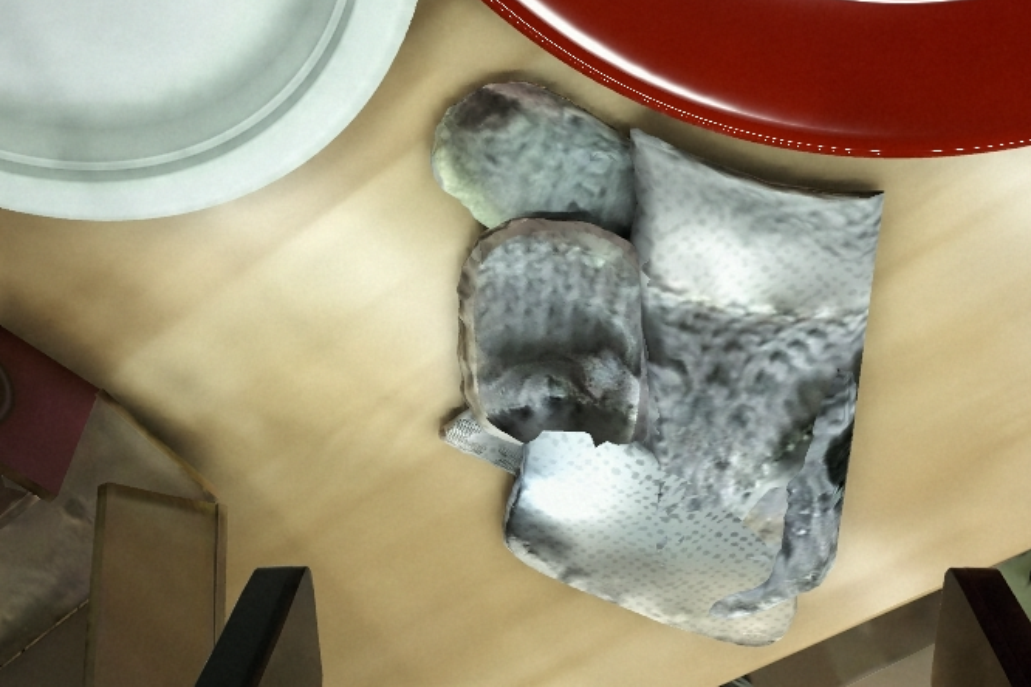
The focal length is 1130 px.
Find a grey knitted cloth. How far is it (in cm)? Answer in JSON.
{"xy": [737, 291], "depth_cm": 28.6}
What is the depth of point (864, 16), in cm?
23.5
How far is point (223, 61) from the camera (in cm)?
24.5
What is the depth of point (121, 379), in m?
0.315
